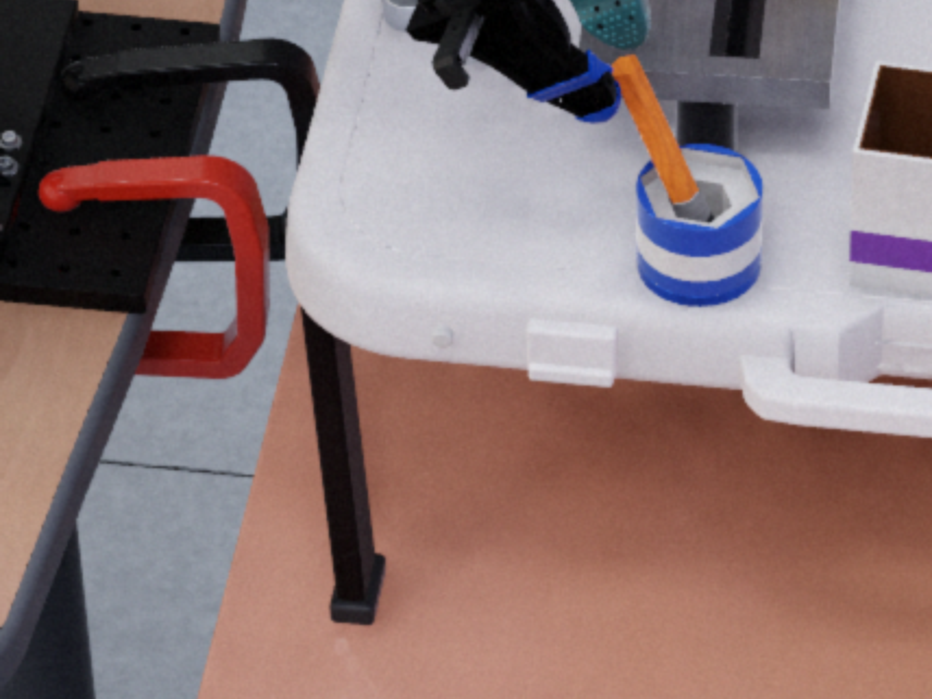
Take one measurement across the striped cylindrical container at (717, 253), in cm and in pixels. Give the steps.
Real span ~ 5.2 cm
Edge pixels: (635, 225), (761, 225)
Span in pixels = 761 - 635 = 126 px
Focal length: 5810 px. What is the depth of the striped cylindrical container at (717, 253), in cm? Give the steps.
Depth = focal length * real span / span in pixels = 5810 * 5.2 / 126 = 239.8 cm
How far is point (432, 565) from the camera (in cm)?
259.4
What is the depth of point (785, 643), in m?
2.565
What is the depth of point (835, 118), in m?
2.479
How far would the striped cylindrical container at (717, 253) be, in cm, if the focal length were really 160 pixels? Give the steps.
Depth = focal length * real span / span in pixels = 160 * 5.2 / 126 = 6.6 cm
